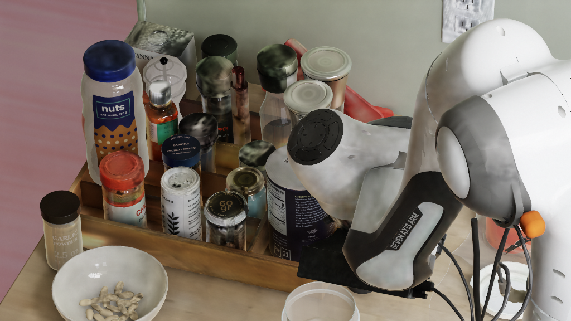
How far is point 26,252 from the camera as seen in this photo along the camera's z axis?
4.020 metres

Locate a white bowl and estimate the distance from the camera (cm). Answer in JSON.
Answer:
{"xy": [122, 261], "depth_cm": 267.4}

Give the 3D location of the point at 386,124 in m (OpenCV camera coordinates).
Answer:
(0.109, -0.039, 2.300)

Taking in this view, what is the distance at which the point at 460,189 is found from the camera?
1.891 meters

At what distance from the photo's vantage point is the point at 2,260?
400.5 cm

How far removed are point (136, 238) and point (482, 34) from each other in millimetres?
841

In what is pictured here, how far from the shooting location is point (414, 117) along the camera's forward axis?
209.3cm

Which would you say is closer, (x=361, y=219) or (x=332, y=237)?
(x=361, y=219)

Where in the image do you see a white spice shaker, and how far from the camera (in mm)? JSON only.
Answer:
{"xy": [184, 198], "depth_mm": 2649}

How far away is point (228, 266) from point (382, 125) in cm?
44.5

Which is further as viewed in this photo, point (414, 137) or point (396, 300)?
point (396, 300)

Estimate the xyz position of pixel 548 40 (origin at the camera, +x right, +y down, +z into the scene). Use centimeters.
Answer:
(34.1, -15.5, 275.3)

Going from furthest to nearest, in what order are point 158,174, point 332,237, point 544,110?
1. point 158,174
2. point 332,237
3. point 544,110

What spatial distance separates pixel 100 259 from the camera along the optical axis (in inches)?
105.20

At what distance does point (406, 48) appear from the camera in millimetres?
2841

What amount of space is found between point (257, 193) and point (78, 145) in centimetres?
159.6

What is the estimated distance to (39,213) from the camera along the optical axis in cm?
409.8

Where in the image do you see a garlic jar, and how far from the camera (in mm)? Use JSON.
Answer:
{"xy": [64, 223], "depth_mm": 2650}

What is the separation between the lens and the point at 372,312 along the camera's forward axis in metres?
2.642

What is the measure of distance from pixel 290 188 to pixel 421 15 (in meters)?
0.344
